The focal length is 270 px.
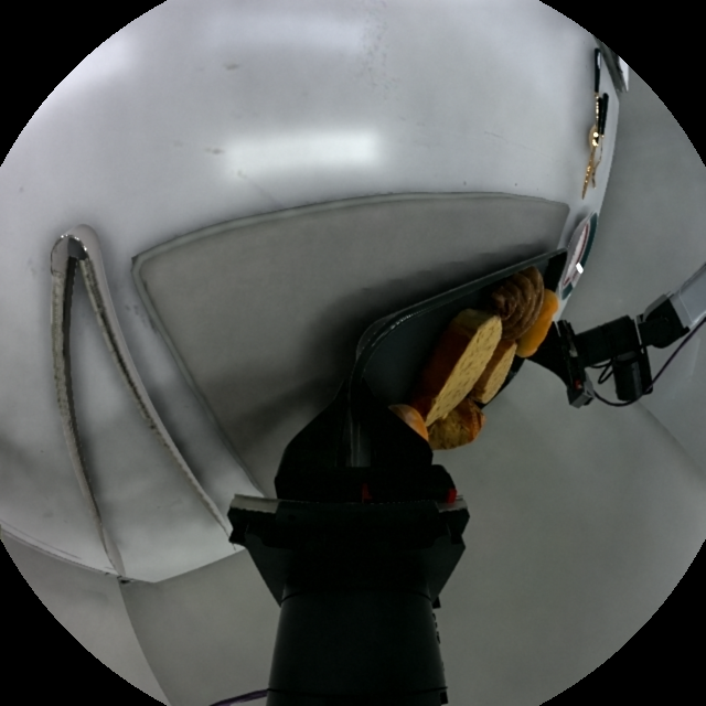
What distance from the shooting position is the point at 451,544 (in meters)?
0.070

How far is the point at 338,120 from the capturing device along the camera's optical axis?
0.085 m

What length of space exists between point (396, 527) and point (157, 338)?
11.8 centimetres

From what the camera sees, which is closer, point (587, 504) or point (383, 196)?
point (383, 196)

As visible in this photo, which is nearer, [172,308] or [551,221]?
[172,308]

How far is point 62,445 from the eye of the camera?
8.2 centimetres

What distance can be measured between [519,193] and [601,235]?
0.603 meters

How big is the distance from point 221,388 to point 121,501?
0.134m

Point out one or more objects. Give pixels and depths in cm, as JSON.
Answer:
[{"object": "bread slice", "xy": [448, 366], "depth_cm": 19.6}, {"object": "white plate", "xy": [574, 264], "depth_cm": 43.4}]

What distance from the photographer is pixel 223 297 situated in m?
0.099

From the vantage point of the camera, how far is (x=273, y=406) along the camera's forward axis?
0.156 m

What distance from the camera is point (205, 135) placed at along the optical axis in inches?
2.51

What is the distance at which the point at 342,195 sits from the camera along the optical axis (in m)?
0.110

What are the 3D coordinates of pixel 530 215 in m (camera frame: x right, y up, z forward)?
(0.172, 0.133, 0.205)

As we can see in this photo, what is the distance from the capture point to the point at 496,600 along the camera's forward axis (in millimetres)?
236

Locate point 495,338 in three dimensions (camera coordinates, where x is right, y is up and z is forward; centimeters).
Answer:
(12.4, 1.3, 21.6)

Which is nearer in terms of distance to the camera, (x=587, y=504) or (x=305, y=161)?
(x=305, y=161)

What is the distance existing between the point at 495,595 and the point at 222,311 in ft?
1.519
